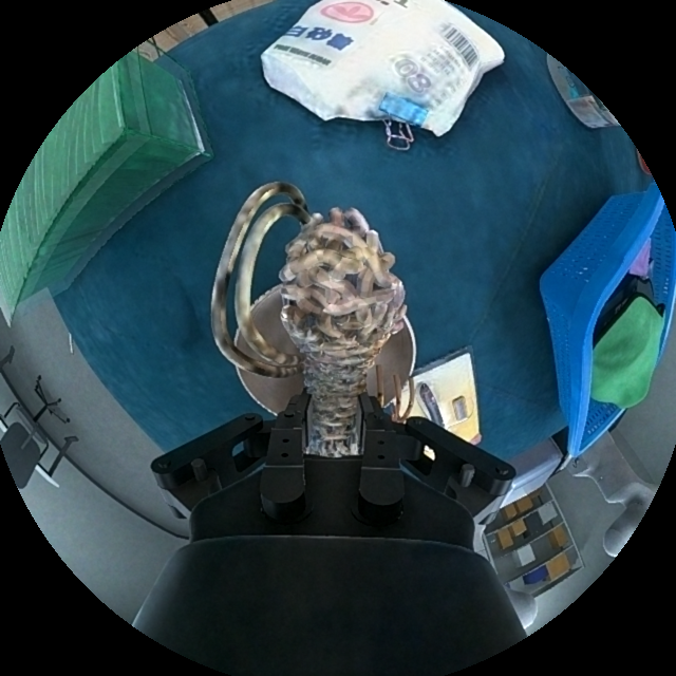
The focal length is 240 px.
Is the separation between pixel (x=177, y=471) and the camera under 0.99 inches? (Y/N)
N

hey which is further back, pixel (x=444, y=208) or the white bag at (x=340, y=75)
Probably pixel (x=444, y=208).

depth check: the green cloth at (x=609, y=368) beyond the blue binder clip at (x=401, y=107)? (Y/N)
Y

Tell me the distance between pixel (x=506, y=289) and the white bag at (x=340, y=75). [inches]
Around 8.8 inches, point to point.

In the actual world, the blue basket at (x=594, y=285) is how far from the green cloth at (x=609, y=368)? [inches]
approx 5.0 inches

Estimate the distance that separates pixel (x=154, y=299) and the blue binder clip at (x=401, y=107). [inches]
Roughly 9.8 inches.

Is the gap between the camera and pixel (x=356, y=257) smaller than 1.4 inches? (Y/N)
N

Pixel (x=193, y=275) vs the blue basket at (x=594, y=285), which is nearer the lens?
The closer one is the blue basket at (x=594, y=285).

